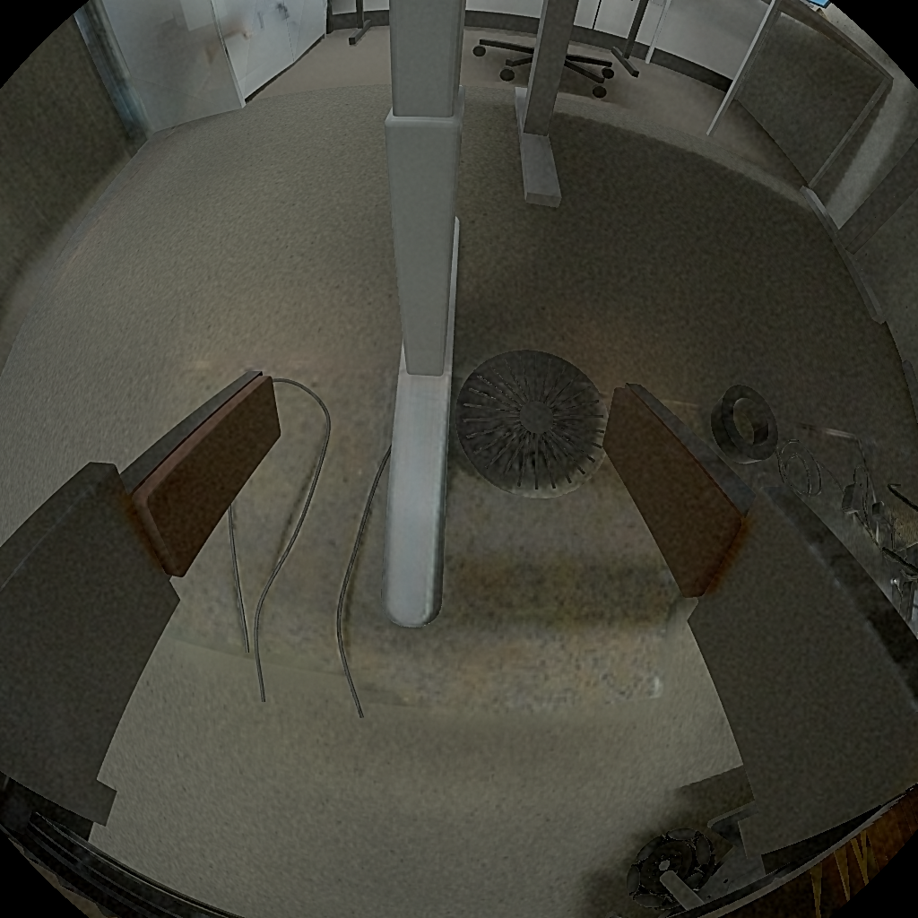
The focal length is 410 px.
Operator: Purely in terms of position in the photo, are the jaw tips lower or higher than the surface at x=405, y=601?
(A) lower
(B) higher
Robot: B
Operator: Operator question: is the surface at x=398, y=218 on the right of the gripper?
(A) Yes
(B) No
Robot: B
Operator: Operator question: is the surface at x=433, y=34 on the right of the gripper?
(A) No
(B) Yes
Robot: A
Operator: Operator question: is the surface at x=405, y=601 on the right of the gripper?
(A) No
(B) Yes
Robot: A
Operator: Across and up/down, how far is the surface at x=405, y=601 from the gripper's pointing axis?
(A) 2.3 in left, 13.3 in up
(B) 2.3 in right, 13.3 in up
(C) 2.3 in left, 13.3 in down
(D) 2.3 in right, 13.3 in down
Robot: C
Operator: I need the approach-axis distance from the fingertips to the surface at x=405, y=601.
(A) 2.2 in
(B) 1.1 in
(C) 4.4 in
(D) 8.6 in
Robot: D
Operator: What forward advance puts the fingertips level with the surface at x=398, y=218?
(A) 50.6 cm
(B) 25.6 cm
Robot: B
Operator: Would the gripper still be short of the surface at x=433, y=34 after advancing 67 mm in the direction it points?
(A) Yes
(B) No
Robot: A
